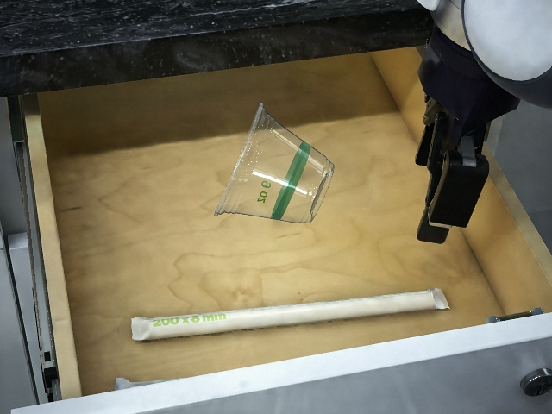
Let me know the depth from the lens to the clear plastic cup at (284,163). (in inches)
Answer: 32.7 inches
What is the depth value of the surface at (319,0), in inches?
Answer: 33.3 inches
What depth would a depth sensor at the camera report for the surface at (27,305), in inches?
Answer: 38.6 inches
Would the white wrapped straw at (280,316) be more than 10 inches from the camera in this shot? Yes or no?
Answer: yes
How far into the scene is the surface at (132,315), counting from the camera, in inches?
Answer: 31.7 inches
